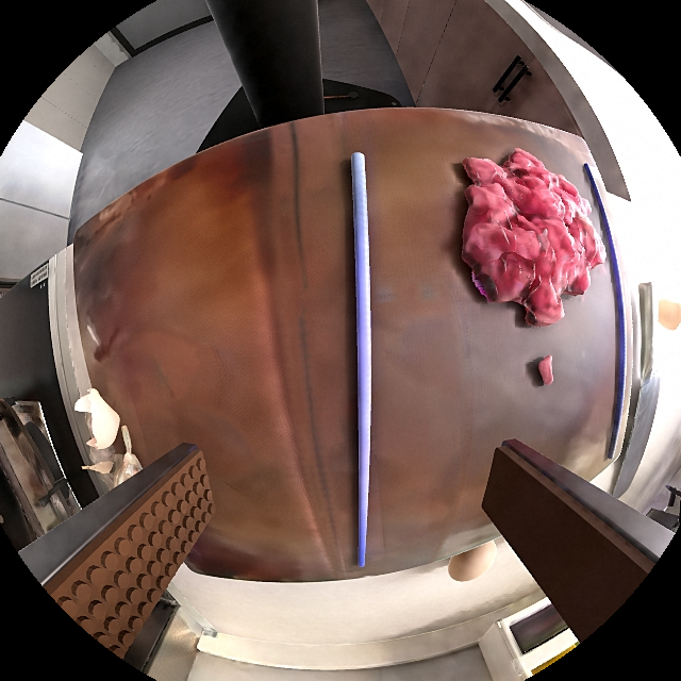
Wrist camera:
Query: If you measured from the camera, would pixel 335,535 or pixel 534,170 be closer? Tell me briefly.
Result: It's pixel 534,170.
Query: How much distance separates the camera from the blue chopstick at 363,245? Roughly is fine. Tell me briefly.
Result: 12 cm, roughly.
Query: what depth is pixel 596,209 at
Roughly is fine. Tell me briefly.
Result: I'd estimate 12 cm.
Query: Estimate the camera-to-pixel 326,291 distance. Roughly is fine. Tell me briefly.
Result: Approximately 13 cm.
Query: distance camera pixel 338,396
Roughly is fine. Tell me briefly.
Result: Close to 13 cm.
